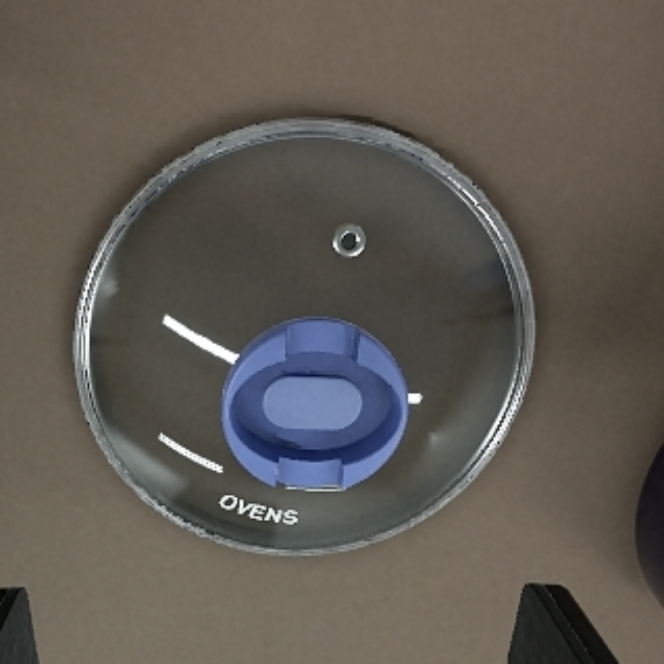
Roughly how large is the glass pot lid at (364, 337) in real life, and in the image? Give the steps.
True size: about 16.9 cm
Edge pixels: (72, 337), (534, 337)
Size in the image = 534 - 72 = 462 px
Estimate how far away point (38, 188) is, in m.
0.219
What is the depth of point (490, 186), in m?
0.219
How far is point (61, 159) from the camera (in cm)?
21.5
